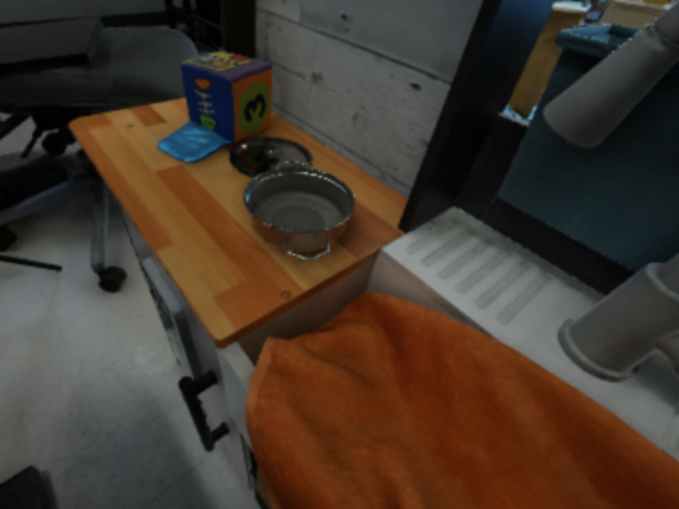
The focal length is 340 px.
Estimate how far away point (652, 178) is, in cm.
20.9
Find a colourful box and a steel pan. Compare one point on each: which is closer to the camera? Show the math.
Colourful box: at (221, 87), depth: about 37.8 cm
Steel pan: at (297, 218), depth: about 33.0 cm
Compare the depths: 33.0 < 37.8
Answer: steel pan
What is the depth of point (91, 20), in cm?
86.3
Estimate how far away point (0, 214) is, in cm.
98.9
